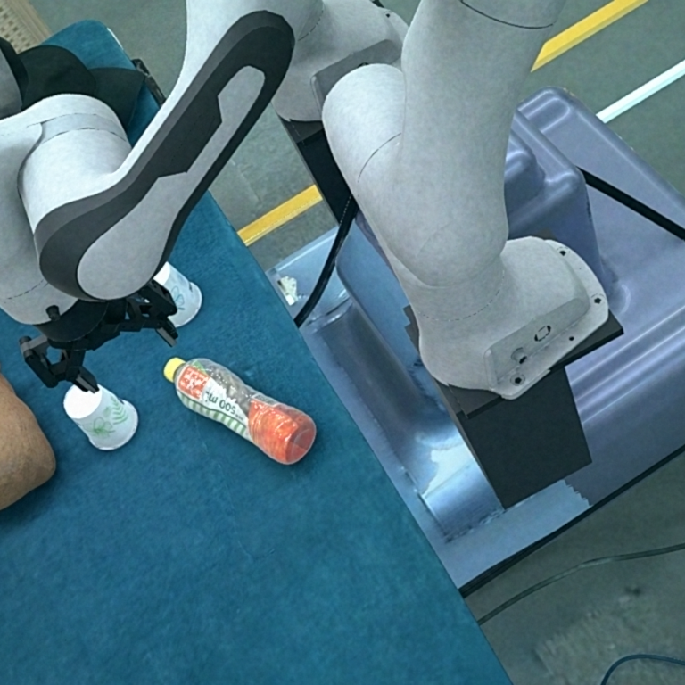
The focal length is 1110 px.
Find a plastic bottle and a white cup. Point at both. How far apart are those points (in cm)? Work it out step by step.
Plastic bottle: at (265, 431), depth ≈ 129.8 cm
White cup: at (103, 430), depth ≈ 140.5 cm
Difference in the image plane ≈ 20.6 cm
Depth difference = 140.5 - 129.8 = 10.7 cm
Straight-line distance = √(difference in the image plane² + depth difference²) = √(20.6² + 10.7²) = 23.2 cm
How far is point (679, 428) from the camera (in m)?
1.688
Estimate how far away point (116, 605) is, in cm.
132.9
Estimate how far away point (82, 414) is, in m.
1.381
